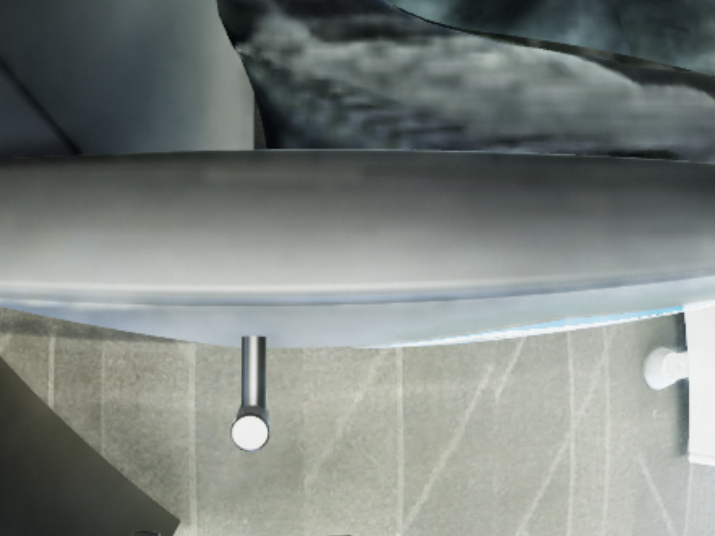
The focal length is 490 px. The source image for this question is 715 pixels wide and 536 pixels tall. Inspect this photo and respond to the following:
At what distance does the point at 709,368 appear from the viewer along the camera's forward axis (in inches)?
28.67

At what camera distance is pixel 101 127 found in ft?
0.23

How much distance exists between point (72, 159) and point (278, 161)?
28mm

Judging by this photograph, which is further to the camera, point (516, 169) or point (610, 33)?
point (610, 33)

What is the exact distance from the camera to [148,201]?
0.188 feet

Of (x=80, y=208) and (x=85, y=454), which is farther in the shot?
(x=85, y=454)

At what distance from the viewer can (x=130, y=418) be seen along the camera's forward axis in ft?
2.18

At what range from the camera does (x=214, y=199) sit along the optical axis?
0.06m

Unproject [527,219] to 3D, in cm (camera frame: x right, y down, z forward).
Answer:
(2.3, -0.6, 6.5)

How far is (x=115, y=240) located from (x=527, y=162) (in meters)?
0.06

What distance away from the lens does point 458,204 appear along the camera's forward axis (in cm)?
6.4

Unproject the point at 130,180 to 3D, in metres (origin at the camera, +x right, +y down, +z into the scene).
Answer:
(-0.029, -0.011, 0.057)

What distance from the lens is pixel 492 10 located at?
533 millimetres

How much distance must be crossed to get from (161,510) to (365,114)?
2.267ft

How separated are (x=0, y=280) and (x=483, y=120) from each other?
9.7cm

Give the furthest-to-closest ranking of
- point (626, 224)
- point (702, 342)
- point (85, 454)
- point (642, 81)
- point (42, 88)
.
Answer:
1. point (702, 342)
2. point (85, 454)
3. point (642, 81)
4. point (626, 224)
5. point (42, 88)

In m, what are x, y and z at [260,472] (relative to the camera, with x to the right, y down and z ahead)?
(-0.134, 0.307, 0.684)

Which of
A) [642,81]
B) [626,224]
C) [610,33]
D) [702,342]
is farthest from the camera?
[702,342]

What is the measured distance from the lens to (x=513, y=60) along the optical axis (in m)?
0.10

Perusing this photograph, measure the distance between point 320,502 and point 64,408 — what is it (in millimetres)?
417

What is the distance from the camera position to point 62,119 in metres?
0.05

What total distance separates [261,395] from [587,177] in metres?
0.13

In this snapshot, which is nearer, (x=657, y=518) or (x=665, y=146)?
(x=665, y=146)
